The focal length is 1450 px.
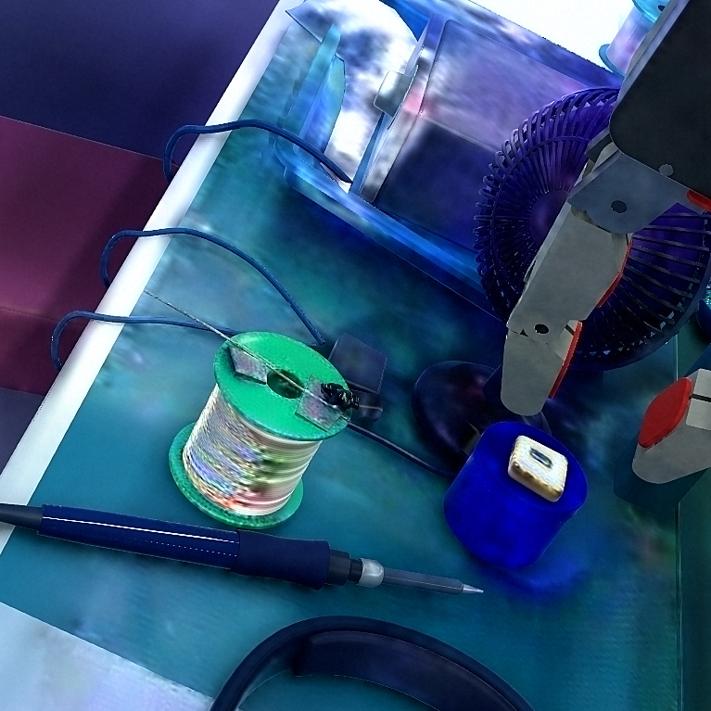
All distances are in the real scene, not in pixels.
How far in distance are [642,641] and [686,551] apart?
3.70 inches

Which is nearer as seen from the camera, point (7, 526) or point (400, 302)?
point (7, 526)

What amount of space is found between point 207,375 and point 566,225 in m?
0.248

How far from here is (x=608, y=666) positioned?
702 millimetres

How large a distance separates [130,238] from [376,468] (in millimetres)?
631

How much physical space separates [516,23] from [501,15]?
1.5 centimetres

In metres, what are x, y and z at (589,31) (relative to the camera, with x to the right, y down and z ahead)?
(0.212, -0.294, 1.310)

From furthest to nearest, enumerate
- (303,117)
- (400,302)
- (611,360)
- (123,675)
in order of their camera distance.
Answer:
(303,117), (400,302), (611,360), (123,675)

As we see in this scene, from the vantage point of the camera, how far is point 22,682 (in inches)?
21.98

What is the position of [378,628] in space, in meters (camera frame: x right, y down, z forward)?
(0.010, 0.116, 0.615)

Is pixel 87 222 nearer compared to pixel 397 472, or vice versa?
pixel 397 472

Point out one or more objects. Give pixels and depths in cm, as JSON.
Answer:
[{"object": "blue cylinder", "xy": [518, 526], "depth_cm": 70.3}, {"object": "solder wire spool", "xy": [243, 456], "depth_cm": 64.8}, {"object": "small white block", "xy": [532, 469], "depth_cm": 70.1}, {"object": "dark blue soldering iron", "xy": [146, 540], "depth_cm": 62.0}, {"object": "dark blue headphones", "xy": [476, 683], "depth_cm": 61.7}]

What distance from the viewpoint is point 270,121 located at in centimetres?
95.4

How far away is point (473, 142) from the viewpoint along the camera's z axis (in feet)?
2.905

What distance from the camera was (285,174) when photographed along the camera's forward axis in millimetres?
897

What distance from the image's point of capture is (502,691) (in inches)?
24.38

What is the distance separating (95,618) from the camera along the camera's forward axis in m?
0.595

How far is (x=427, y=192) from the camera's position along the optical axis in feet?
2.984
